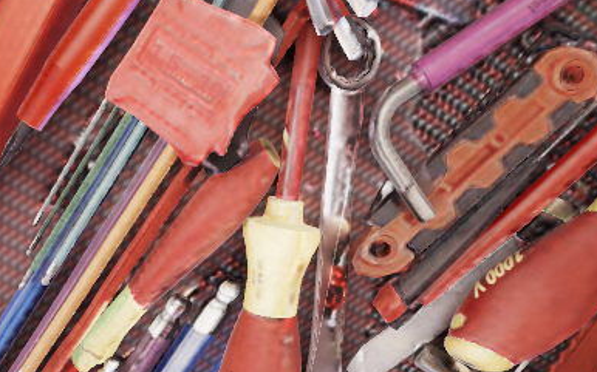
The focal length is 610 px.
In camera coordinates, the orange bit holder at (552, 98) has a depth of 9in.
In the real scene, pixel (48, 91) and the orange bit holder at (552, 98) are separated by 6in, point to point.
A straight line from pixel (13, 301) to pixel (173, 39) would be 4in long.
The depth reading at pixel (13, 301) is 8in.
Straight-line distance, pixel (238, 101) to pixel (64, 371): 4in.
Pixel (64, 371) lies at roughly 8in from the camera.
